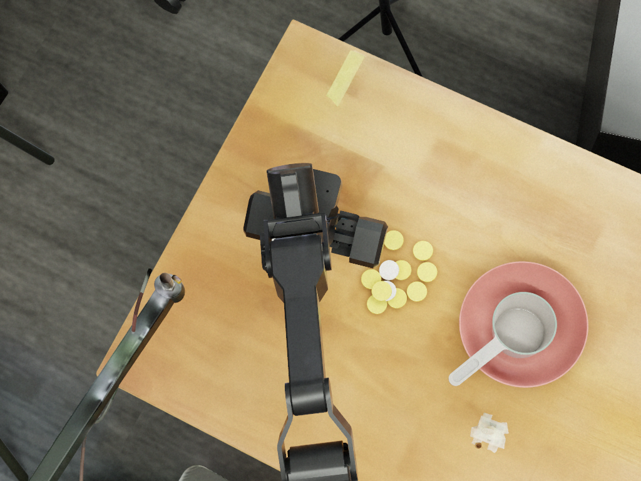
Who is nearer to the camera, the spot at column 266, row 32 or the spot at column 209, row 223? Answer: spot at column 209, row 223
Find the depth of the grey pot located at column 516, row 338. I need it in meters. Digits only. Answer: 1.64
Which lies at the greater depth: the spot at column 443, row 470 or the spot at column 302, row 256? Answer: spot at column 443, row 470
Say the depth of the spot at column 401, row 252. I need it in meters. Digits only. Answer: 1.70
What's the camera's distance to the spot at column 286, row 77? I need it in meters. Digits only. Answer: 1.78
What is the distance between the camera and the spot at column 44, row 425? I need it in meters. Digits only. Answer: 2.44
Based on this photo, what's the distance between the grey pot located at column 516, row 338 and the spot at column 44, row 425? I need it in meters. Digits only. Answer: 1.18
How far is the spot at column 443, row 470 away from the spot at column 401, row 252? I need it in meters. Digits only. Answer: 0.31
